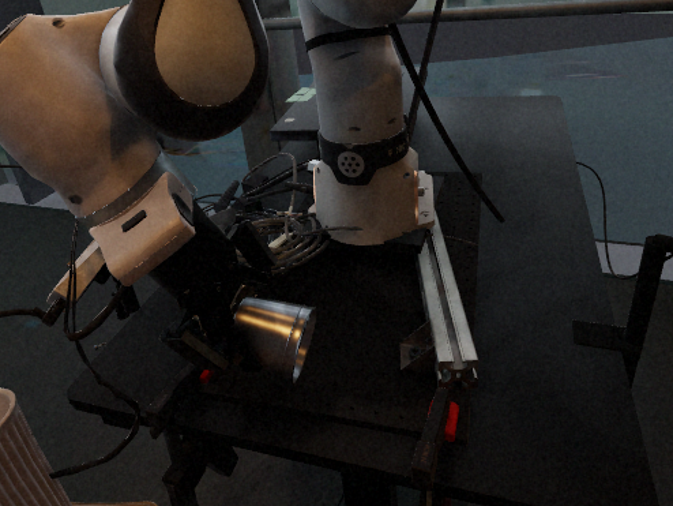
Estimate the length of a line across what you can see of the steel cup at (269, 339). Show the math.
Actual size ≈ 6.4 cm
Edge pixels: (262, 367), (279, 301)
Apparent size = √((279 - 262)² + (367 - 301)²) = 68 px
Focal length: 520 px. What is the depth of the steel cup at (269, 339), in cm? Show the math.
Distance = focal length × actual size / apparent size = 520 × 6.4 / 68 = 48.9 cm
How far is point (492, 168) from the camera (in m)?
0.975
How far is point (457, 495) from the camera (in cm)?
45.8
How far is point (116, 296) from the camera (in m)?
0.403
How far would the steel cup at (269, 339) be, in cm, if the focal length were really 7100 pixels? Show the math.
Distance = focal length × actual size / apparent size = 7100 × 6.4 / 68 = 668.2 cm
